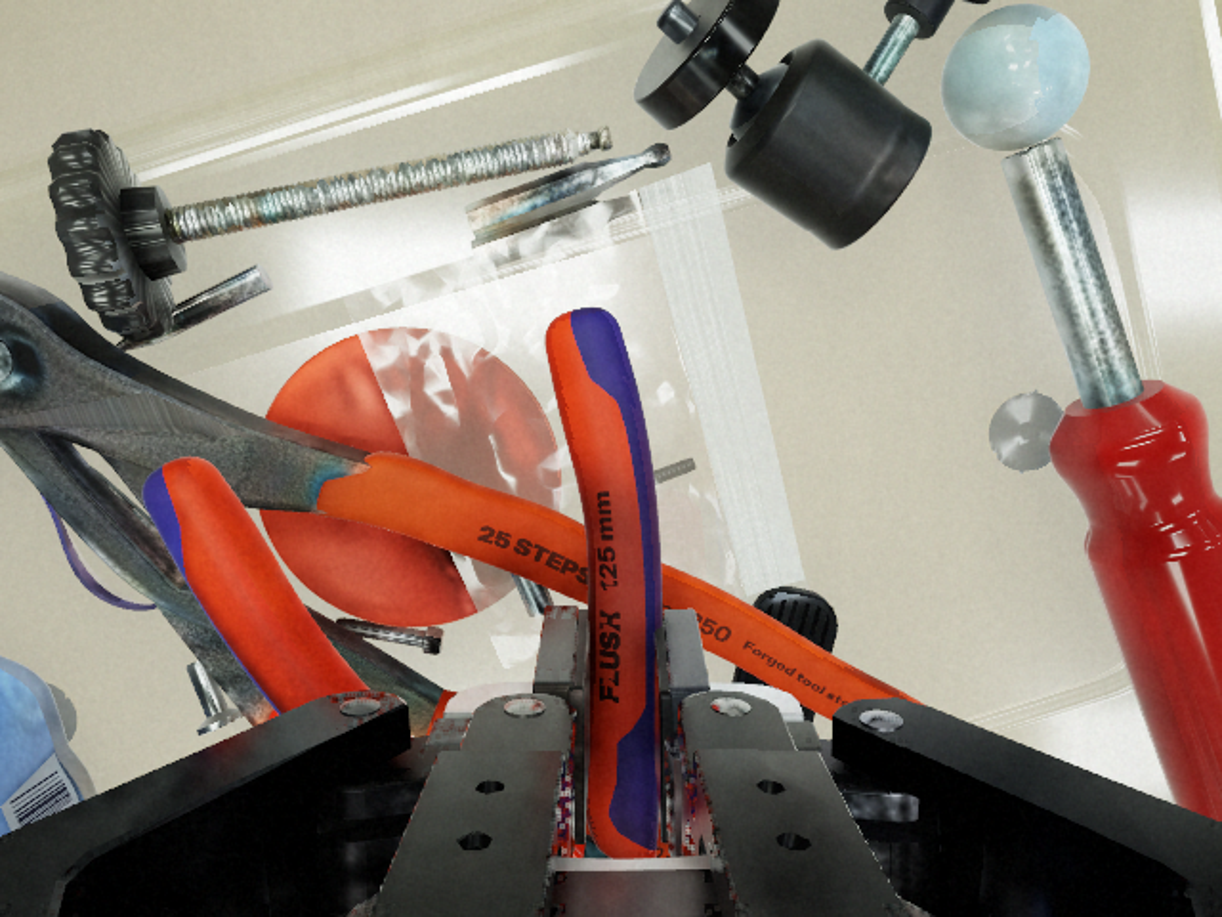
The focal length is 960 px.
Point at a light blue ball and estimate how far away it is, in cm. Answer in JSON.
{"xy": [1033, 63], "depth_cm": 16.6}
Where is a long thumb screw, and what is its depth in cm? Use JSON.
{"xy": [126, 241], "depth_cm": 16.6}
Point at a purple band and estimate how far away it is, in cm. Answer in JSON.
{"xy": [105, 597], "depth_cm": 19.9}
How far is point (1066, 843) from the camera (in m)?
0.09
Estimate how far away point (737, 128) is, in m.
0.17
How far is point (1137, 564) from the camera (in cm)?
18.4
